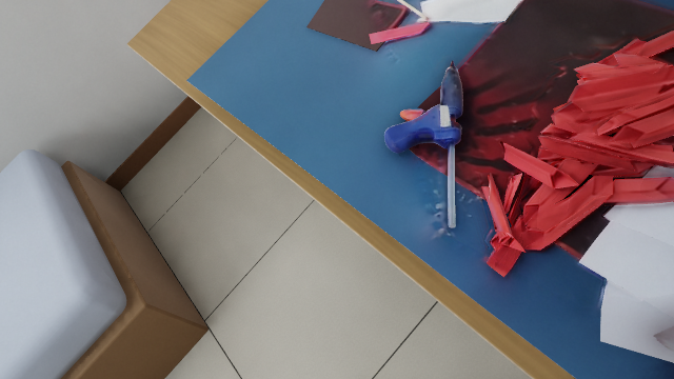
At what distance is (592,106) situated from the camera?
0.425 m

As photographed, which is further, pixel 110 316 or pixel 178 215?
pixel 178 215

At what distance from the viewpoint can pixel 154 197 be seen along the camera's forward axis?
2080 mm

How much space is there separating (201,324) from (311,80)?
111.6 centimetres

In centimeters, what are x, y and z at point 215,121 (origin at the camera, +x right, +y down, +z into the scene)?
(-58.8, -32.8, 216.9)

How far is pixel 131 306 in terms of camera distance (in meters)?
1.353

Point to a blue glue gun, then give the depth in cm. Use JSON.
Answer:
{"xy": [422, 127], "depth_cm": 53.2}

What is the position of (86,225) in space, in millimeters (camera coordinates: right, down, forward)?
(-871, 127, 1563)

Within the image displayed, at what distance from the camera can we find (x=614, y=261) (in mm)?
395

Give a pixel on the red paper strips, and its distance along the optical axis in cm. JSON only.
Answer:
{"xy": [608, 91], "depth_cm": 42.3}

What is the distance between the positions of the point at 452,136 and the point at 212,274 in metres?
1.371

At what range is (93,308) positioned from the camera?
125.1 centimetres

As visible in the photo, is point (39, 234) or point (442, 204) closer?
point (442, 204)

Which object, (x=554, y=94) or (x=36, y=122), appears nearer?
(x=554, y=94)

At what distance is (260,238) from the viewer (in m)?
1.669

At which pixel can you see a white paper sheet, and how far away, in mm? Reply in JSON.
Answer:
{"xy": [647, 333], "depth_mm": 361}

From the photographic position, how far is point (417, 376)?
1187mm

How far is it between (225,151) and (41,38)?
0.817 metres

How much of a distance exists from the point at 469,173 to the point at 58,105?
194.6cm

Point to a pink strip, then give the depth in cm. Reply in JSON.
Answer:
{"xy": [405, 33], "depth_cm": 66.7}

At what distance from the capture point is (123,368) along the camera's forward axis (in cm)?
139.7
